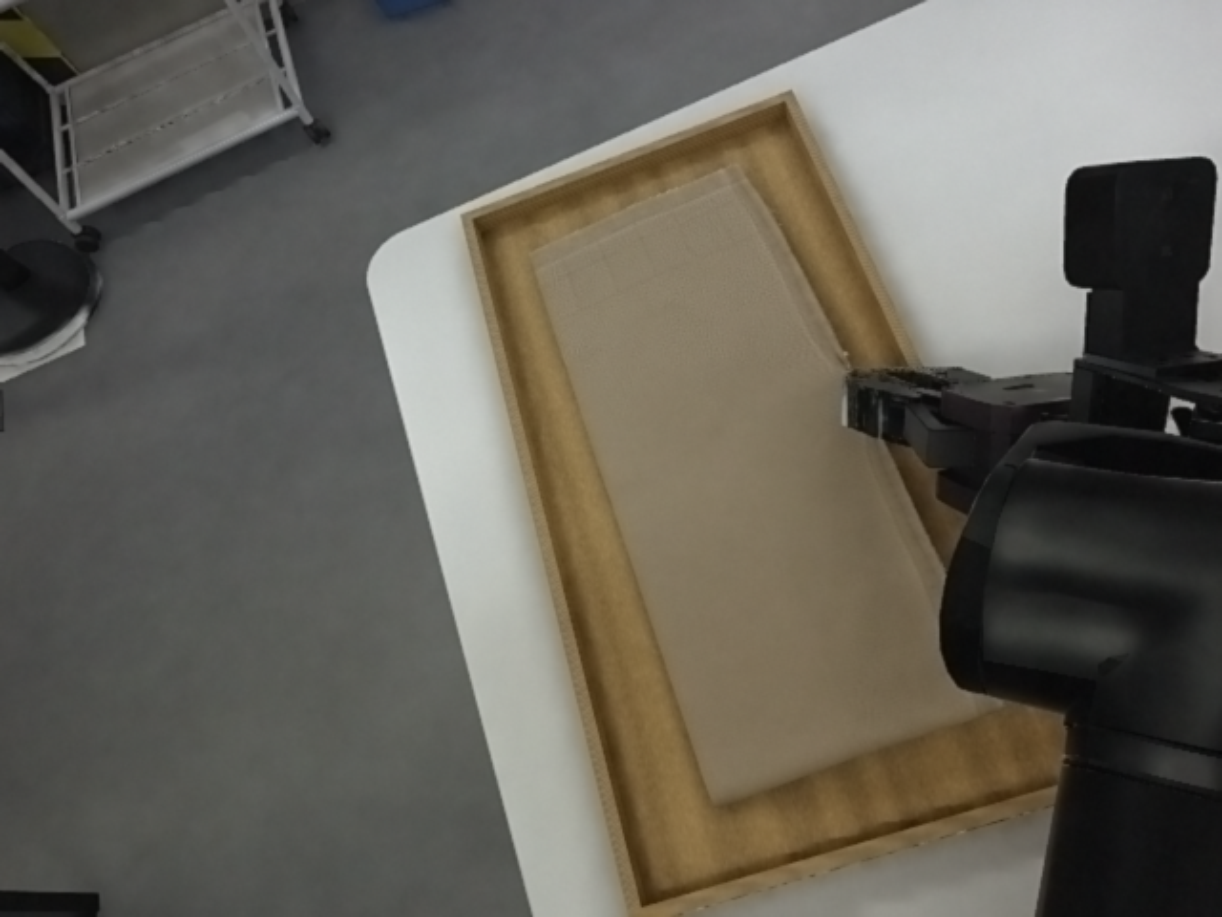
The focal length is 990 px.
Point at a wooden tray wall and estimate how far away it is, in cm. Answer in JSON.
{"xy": [564, 614], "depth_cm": 59.8}
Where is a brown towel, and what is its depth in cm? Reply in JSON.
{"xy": [768, 570], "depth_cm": 56.7}
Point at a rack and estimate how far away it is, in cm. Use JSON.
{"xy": [151, 98], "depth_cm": 208.2}
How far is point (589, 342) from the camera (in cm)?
68.0
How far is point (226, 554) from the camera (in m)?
1.67
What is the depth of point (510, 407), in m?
0.67
